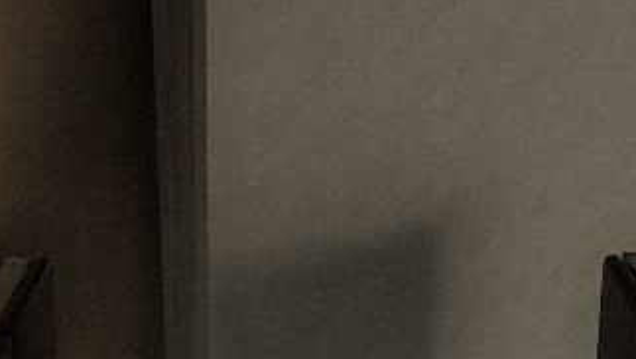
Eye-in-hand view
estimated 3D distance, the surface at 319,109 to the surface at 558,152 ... 3 cm.
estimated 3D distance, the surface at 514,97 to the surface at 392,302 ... 3 cm.
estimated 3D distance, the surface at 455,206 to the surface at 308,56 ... 3 cm.
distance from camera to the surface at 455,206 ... 16 cm.
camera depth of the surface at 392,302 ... 16 cm.
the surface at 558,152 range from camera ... 17 cm.
